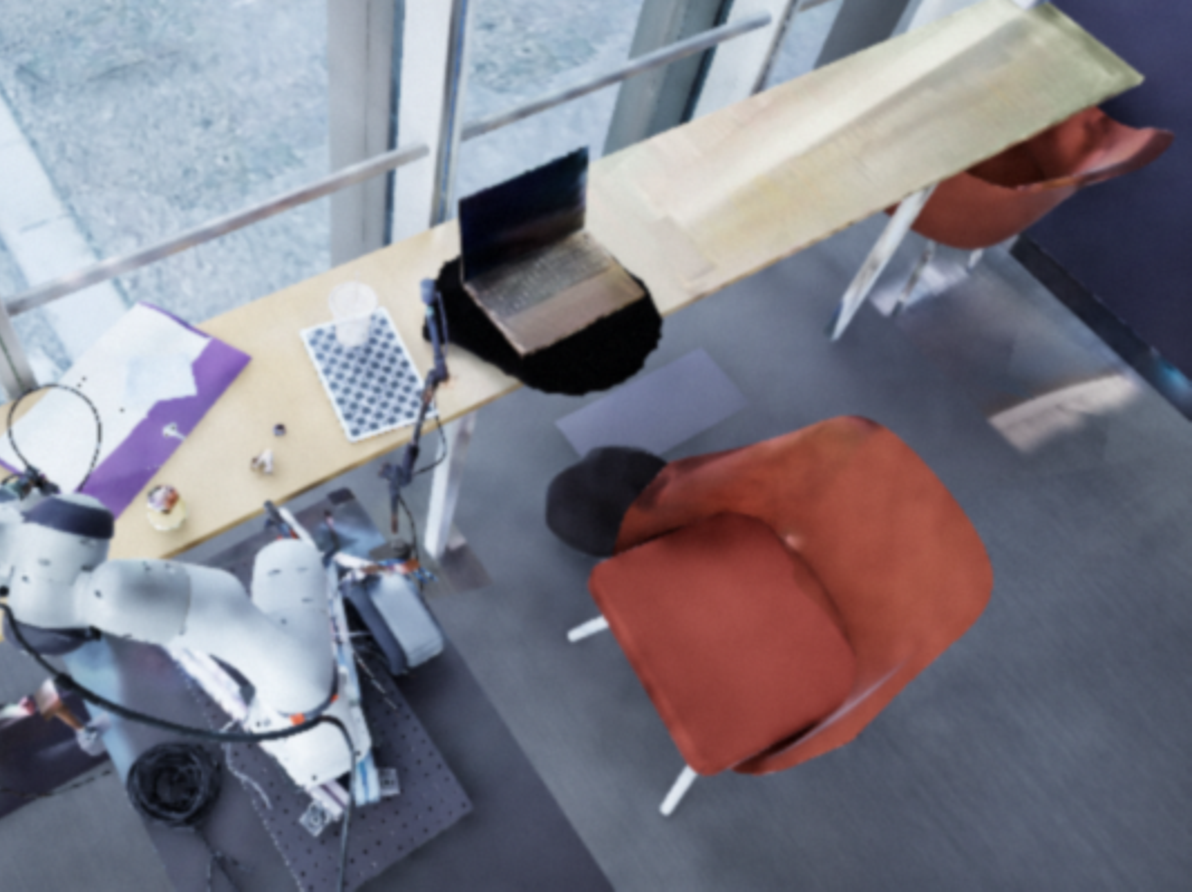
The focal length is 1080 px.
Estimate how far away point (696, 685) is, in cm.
229.4
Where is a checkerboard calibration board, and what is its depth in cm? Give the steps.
Location: (381, 394)
Opposite edges: (324, 392), (408, 353)
Apparent size = √((408 - 324)² + (392 - 353)²) = 93 px
Real size ≈ 20.4 cm
Depth = focal length × real size / apparent size = 1080 × 20.4 / 93 = 236.9 cm
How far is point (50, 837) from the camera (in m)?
2.428
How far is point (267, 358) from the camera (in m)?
2.267
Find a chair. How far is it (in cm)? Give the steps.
Location: (853, 560)
Opposite edges: (633, 670), (952, 498)
Apparent size = √((952 - 633)² + (670 - 498)²) = 362 px
Real size ≈ 74.5 cm
Depth = focal length × real size / apparent size = 1080 × 74.5 / 362 = 222.3 cm
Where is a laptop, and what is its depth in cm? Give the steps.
Location: (528, 280)
Opposite edges: (510, 177), (574, 330)
Apparent size = √((574 - 510)² + (330 - 177)²) = 166 px
Real size ≈ 35.0 cm
Depth = focal length × real size / apparent size = 1080 × 35.0 / 166 = 227.7 cm
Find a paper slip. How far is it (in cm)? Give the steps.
Location: (133, 374)
Opposite edges: (118, 382), (192, 370)
Apparent size = √((192 - 118)² + (382 - 370)²) = 75 px
Real size ≈ 14.7 cm
Depth = focal length × real size / apparent size = 1080 × 14.7 / 75 = 211.7 cm
